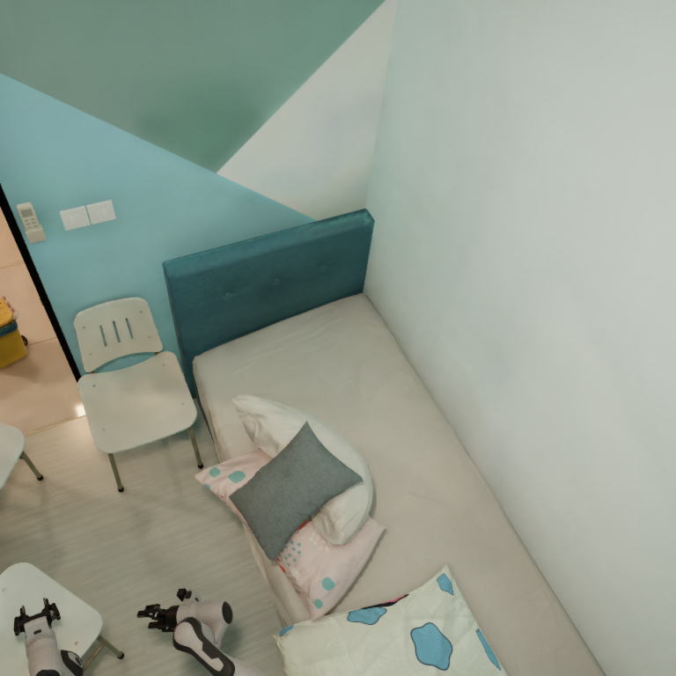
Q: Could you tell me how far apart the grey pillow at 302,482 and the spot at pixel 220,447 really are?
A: 0.61 m.
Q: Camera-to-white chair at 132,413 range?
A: 2.78 m.
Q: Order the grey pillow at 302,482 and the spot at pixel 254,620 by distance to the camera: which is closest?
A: The grey pillow at 302,482.
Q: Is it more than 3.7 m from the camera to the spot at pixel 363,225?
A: No.
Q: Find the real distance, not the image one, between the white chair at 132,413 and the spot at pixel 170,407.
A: 0.16 m.
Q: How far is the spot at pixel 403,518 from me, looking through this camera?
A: 2.55 m.
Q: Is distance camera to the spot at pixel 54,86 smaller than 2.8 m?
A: Yes.
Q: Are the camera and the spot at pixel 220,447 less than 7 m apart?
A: Yes.
